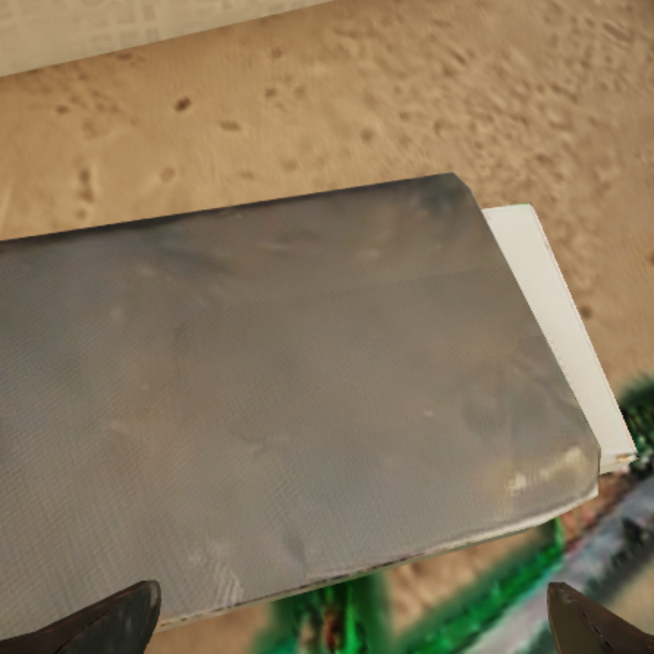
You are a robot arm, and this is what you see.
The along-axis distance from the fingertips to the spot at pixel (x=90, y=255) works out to 6.0 inches.
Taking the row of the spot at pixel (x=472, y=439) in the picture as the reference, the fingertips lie below it.
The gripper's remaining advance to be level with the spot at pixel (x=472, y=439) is 5.4 inches.
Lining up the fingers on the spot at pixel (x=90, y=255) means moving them 4.5 inches to the left and 2.4 inches up.
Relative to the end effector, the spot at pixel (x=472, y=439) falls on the right.
